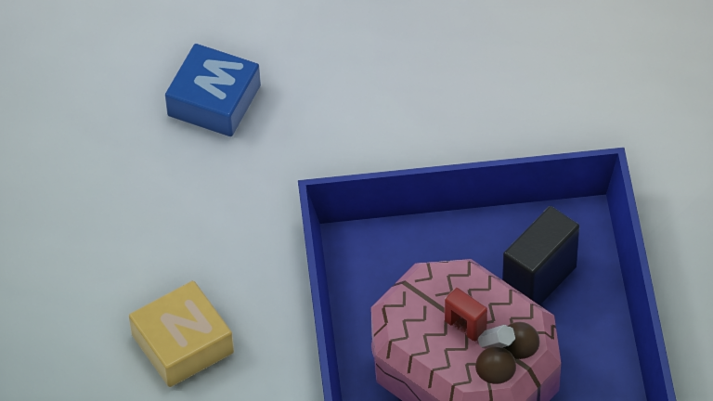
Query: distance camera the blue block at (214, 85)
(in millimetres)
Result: Roughly 1165 mm.
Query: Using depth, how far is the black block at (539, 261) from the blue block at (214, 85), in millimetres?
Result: ~163 mm
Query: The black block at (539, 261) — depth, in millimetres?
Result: Roughly 1090 mm.
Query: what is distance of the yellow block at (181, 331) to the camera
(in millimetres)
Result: I'd estimate 1097 mm.
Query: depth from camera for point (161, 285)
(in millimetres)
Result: Its depth is about 1128 mm.
